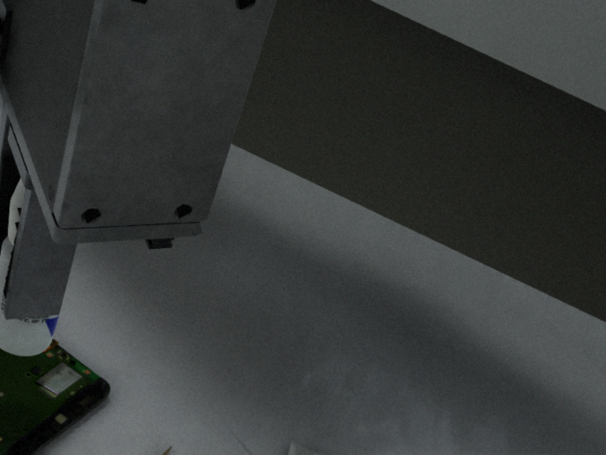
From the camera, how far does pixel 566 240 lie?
7.192 feet

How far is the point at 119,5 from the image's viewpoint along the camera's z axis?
0.24m

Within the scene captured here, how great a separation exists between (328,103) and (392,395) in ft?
5.92

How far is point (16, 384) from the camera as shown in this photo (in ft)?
1.49

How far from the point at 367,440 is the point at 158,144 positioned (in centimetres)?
26.4

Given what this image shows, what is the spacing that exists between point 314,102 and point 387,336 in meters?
1.75

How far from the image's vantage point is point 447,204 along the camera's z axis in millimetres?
2141

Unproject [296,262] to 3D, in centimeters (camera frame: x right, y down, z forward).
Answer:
(-0.4, 2.0, 59.0)

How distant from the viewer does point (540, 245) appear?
2143 mm

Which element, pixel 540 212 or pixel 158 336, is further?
pixel 540 212

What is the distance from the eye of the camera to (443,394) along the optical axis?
546mm

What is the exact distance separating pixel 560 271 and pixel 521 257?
8.4cm

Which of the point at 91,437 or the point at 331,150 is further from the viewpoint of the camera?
the point at 331,150

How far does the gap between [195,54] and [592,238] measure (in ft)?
6.81

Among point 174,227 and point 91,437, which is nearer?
point 174,227

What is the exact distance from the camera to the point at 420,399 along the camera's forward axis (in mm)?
537

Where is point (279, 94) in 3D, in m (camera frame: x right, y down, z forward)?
(-0.050, -0.283, 2.258)

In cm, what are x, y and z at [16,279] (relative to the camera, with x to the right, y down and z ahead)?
(-10.2, 1.8, 37.8)

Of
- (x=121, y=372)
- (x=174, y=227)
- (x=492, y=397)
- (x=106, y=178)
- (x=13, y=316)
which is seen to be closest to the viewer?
(x=106, y=178)

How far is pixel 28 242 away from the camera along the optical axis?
36.8 centimetres

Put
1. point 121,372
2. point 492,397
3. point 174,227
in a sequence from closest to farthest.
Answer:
point 174,227 < point 121,372 < point 492,397

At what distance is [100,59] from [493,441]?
0.34 meters

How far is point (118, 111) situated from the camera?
0.874 ft
